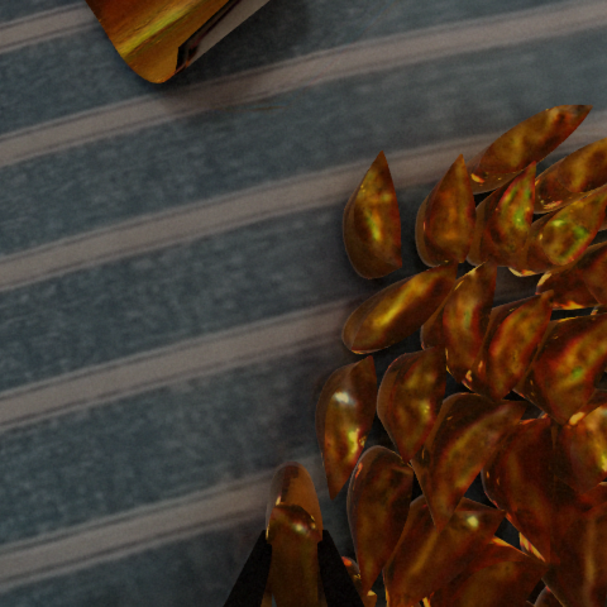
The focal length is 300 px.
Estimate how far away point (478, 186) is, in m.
0.158
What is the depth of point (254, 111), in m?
0.180
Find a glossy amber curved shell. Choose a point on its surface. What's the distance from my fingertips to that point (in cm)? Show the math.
Where the fingertips would meet: pixel (294, 540), depth ≈ 10.7 cm
Glossy amber curved shell: pixel (290, 482), depth ≈ 10.2 cm
Forward = object depth − fingertip depth = 10.2 − 10.7 = -0.5 cm
Right of the fingertips ≈ -0.2 cm
Down from the fingertips ≈ -2.4 cm
Total distance = √(forward² + right² + down²) = √((-0.5)² + (-0.2)² + (-2.4)²) = 2.5 cm
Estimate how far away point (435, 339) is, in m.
0.143
